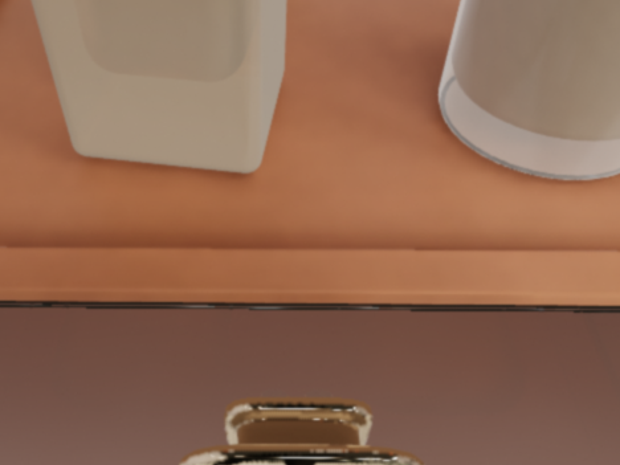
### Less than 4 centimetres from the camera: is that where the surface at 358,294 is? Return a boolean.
False

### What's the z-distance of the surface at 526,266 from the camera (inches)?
3.4 inches.

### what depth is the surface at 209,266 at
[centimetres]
8.4 centimetres.

